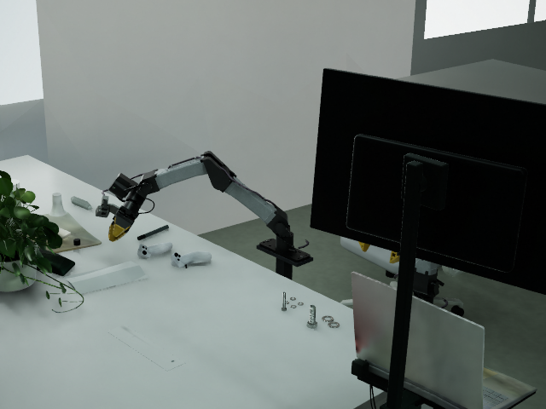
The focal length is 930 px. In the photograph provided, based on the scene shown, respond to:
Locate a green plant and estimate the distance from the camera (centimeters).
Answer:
(12, 279), 296.7 centimeters

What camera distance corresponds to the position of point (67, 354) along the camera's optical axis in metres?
2.641

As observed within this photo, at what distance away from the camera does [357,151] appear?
2.047m

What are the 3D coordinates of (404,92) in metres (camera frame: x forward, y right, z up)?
(1.976, 0.281, 0.239)

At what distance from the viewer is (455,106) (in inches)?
75.20

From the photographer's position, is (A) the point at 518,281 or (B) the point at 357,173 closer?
(A) the point at 518,281

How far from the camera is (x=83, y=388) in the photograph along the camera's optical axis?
8.120ft

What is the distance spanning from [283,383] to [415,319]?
1.908 feet

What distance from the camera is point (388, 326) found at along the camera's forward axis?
2.143 meters

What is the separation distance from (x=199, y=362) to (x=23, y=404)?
0.490 metres

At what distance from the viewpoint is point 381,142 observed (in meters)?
2.007

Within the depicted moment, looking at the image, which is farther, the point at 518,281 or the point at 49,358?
the point at 49,358

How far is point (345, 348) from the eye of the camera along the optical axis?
2691 mm

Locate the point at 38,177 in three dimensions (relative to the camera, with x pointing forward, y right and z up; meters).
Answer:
(4.005, -1.011, 0.116)

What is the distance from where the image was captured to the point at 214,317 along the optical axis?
9.372 feet

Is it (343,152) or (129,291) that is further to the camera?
(129,291)

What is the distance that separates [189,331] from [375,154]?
1.016 m

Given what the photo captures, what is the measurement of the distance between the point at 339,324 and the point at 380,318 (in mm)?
684

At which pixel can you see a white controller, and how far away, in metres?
[177,262], 3.176 metres
